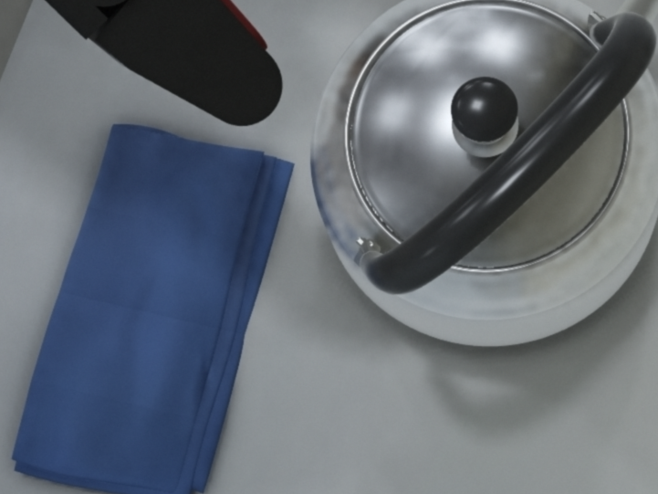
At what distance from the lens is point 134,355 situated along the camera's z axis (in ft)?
1.582

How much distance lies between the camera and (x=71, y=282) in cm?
49.3

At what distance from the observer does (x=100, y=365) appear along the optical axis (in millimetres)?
483

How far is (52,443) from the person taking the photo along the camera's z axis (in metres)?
0.480

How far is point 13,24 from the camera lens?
61.13 inches

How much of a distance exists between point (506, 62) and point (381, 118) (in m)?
0.054

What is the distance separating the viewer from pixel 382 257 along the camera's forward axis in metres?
0.326

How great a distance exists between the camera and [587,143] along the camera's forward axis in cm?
36.9

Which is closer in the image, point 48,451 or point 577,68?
point 577,68

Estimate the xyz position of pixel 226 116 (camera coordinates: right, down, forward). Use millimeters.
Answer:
(-31, -40, 300)

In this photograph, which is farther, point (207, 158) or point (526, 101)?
point (207, 158)

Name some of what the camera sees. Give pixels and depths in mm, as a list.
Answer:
- blue cloth (120, 337): 485 mm
- silver kettle (422, 259): 312 mm

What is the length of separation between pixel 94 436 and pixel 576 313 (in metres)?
0.237

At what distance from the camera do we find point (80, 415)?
47.9 centimetres

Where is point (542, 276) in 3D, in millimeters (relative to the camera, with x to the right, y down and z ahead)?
(84, 12, 378)

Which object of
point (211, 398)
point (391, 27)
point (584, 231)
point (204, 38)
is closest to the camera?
point (204, 38)

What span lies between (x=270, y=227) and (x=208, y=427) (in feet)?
0.334

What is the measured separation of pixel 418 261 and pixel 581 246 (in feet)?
0.310
